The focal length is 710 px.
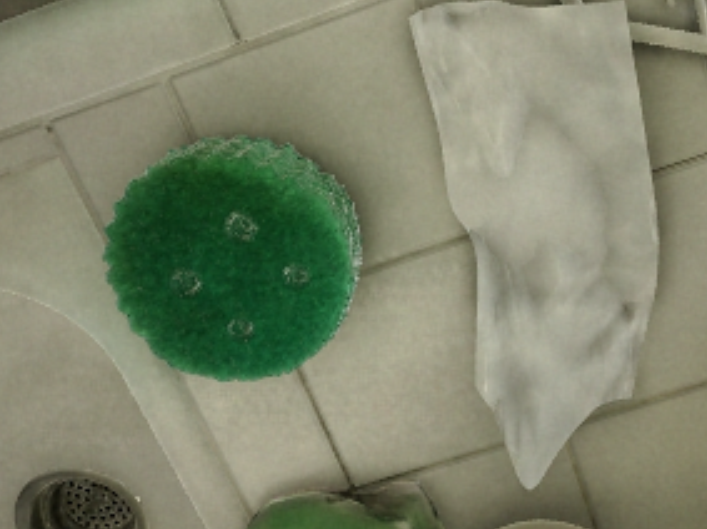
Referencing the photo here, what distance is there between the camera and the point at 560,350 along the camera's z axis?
1.029 ft

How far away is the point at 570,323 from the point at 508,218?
5.6 centimetres

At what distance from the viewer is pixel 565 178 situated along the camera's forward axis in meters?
0.30

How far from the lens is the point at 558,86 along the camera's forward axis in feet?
0.91

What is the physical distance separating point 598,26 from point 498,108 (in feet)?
0.17

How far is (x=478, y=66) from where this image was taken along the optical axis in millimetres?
283

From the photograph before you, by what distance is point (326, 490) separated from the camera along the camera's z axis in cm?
37.5

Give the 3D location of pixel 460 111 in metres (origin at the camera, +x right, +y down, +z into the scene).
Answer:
(0.047, -0.065, 0.292)

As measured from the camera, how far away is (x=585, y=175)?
0.987 ft

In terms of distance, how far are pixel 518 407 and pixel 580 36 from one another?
0.16 metres

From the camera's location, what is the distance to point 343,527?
14.47 inches

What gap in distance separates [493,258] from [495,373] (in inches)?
2.07

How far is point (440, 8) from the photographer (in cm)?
27.8

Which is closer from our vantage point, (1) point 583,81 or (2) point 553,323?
(1) point 583,81

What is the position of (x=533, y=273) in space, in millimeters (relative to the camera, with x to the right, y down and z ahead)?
(84, 4, 319)

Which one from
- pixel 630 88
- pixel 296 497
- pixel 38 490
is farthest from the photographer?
pixel 38 490

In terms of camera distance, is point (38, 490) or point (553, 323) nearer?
point (553, 323)
